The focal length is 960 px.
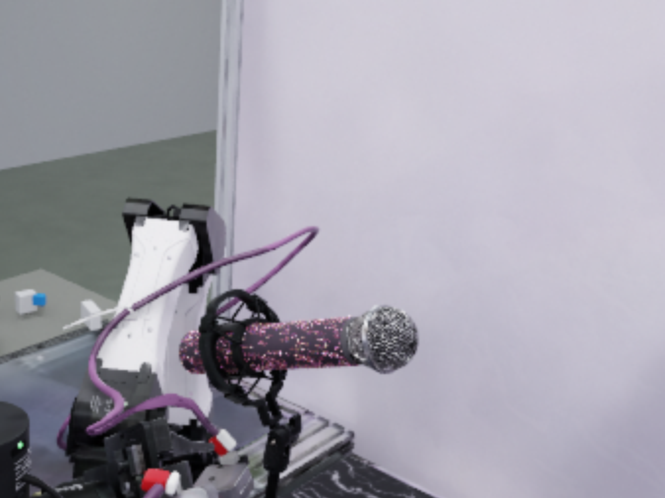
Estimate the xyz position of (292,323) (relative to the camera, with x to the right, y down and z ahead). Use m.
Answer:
(-0.033, 0.061, 0.778)

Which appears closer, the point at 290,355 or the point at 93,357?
the point at 290,355

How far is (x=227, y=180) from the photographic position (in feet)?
4.93

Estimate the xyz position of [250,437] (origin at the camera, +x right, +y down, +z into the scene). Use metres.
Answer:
(-0.122, 0.281, 1.434)

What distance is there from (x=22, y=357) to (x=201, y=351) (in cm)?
94.0

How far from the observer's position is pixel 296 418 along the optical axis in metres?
0.83

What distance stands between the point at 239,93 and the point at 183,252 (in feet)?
1.75

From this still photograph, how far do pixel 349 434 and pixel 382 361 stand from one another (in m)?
0.79

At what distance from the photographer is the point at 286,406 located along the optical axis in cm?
153.4

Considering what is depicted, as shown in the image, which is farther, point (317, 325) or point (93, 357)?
point (93, 357)

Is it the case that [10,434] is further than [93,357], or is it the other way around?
[93,357]

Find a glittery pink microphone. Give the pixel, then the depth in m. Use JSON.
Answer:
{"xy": [286, 345], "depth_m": 0.766}

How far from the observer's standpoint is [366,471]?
1.37m

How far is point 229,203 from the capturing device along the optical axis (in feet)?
4.97

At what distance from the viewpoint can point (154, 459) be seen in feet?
1.99

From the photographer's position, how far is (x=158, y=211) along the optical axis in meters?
1.08

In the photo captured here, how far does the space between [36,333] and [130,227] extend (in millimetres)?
835

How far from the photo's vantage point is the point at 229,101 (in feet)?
4.79
